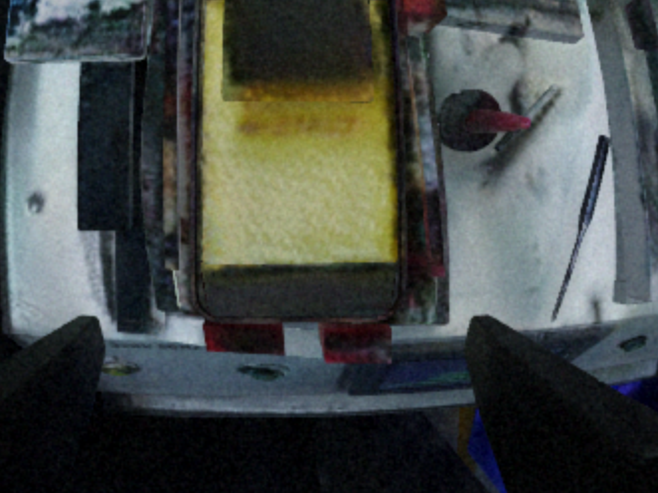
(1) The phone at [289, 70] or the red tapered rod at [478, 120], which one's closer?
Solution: The phone, it seems.
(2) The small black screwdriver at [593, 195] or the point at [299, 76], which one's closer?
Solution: The point at [299, 76], it seems.
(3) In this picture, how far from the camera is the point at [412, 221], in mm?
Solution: It's roughly 167 millimetres from the lens.
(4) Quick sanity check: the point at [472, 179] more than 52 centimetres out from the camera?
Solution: No
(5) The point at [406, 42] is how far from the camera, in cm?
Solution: Looks like 16.2 centimetres.
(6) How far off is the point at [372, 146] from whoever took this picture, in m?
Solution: Looks like 0.154 metres.
